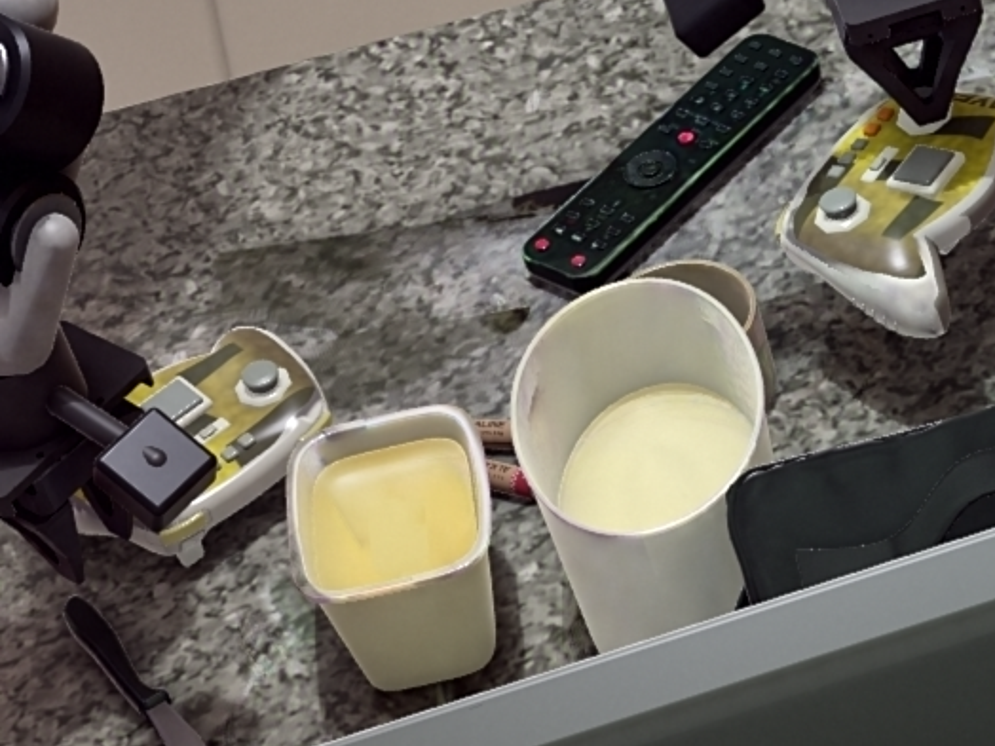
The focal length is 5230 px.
What does the margarine tub @ <382, 509> measure across, in feet? about 0.3 ft
Find the distance between the black handled knife @ <105, 653> and the camera. (Unit: feet) about 8.2 ft
